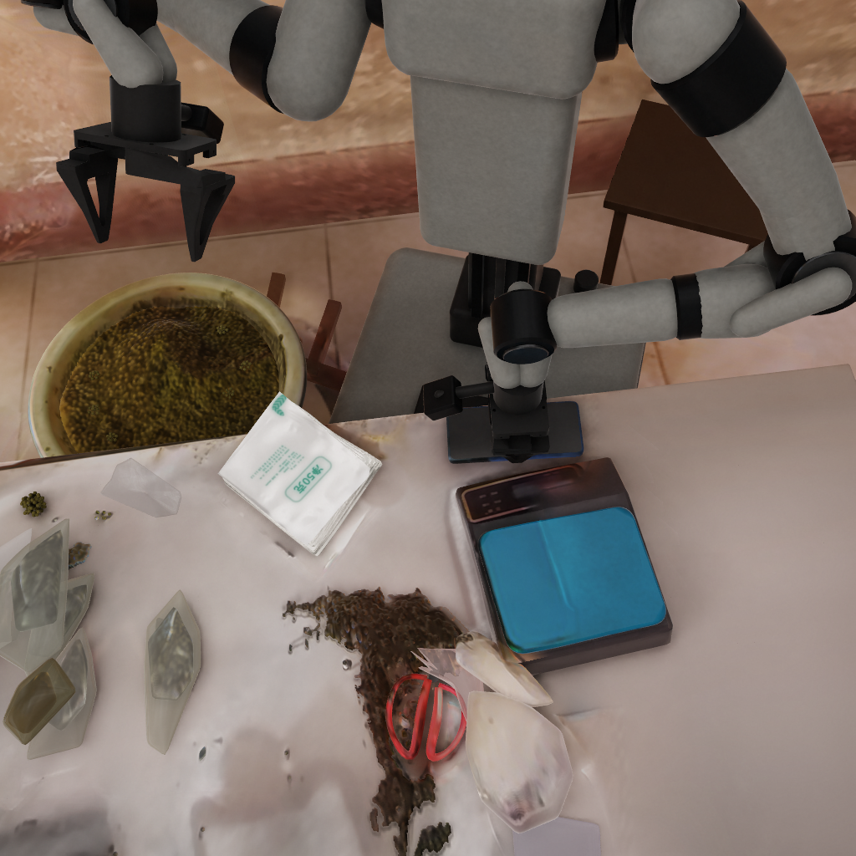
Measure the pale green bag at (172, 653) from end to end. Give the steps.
Actual size ≈ 15.6 cm
Opposite edges: (172, 596), (172, 738)
Size in pixels = 738 - 596 = 142 px
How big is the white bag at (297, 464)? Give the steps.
Actual size ≈ 12.4 cm
Opposite edges: (260, 509), (326, 431)
Size in pixels = √((326 - 260)² + (509 - 431)²) = 102 px
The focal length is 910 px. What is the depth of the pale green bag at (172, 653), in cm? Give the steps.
Distance from the camera = focal length · actual size / size in pixels = 910 · 15.6 / 142 = 100.0 cm
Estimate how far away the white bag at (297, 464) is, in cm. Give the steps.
Distance from the camera = focal length · actual size / size in pixels = 910 · 12.4 / 102 = 110.6 cm
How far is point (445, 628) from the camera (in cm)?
102.5
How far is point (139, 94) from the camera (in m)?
0.737
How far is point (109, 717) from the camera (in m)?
1.009
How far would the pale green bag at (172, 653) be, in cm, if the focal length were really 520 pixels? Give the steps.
Distance from the camera = focal length · actual size / size in pixels = 520 · 15.6 / 142 = 57.1 cm
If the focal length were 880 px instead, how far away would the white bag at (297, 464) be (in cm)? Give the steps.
Distance from the camera = focal length · actual size / size in pixels = 880 · 12.4 / 102 = 107.0 cm
